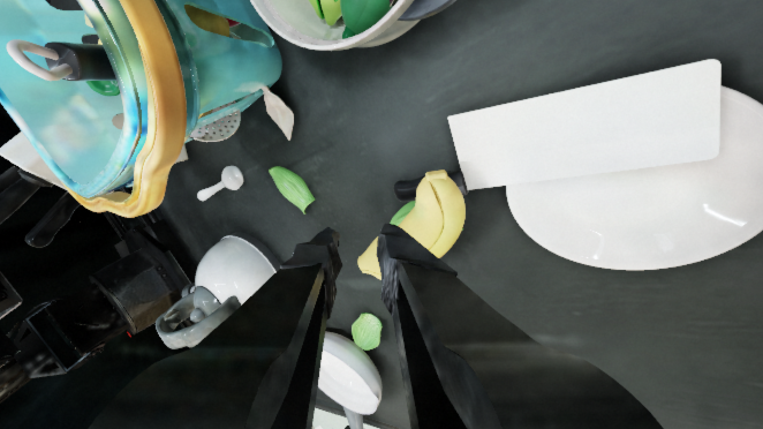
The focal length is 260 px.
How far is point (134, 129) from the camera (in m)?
0.113
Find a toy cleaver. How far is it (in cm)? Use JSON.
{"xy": [654, 130], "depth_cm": 11.6}
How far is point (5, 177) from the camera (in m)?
0.231
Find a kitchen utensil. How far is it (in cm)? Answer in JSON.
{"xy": [80, 64], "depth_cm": 8.9}
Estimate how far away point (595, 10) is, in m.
0.122
